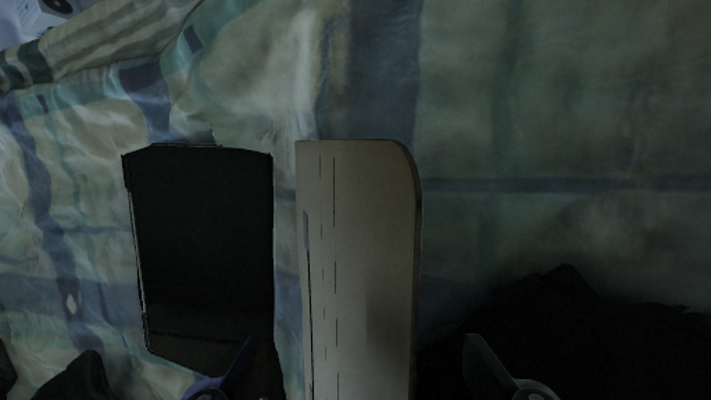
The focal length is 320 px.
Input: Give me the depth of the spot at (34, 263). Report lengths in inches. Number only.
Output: 21.2
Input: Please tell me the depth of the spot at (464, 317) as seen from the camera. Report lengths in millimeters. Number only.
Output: 246
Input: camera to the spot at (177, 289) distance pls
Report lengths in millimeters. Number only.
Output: 392
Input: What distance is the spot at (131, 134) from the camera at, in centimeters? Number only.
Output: 37.3
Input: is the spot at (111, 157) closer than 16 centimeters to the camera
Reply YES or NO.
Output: NO.
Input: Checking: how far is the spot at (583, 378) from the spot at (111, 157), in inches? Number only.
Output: 20.3
